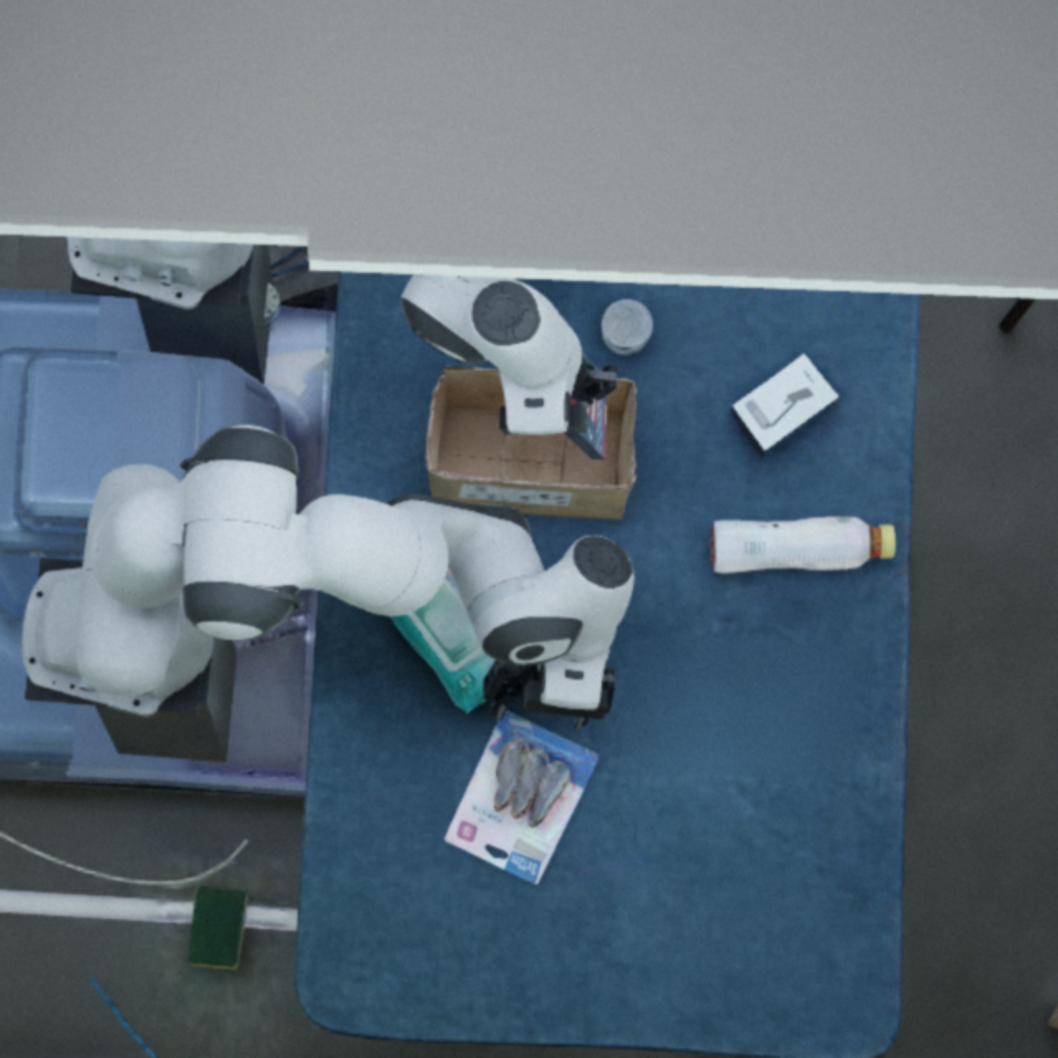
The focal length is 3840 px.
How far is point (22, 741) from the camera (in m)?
4.962
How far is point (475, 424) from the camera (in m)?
4.607
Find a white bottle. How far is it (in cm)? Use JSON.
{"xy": [847, 546], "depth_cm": 452.7}
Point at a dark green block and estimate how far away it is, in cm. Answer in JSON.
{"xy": [207, 949], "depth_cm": 516.4}
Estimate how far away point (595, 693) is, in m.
4.244
